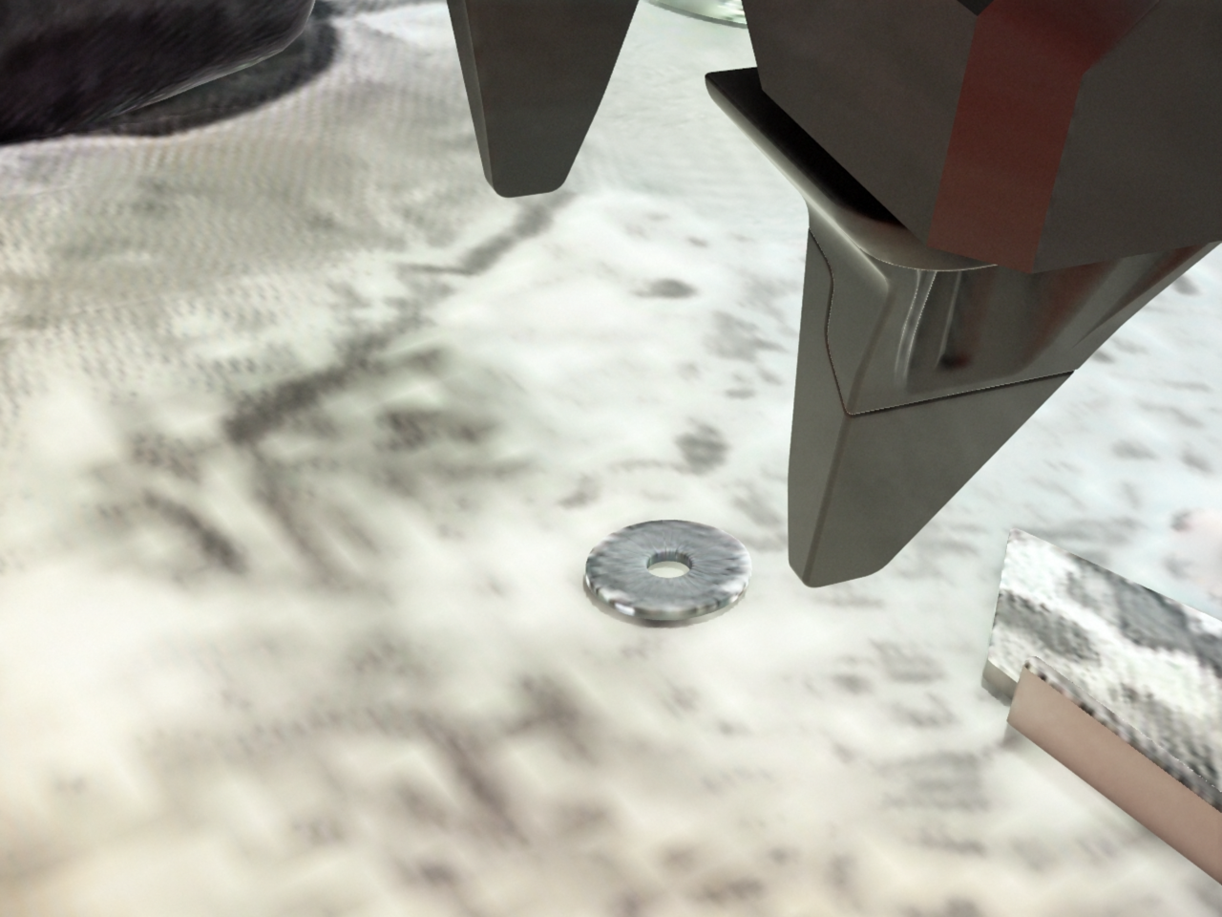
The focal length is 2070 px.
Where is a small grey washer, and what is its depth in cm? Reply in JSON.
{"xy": [619, 561], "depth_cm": 30.0}
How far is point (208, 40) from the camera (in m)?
0.40
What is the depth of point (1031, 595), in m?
0.29
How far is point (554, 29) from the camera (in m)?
0.29
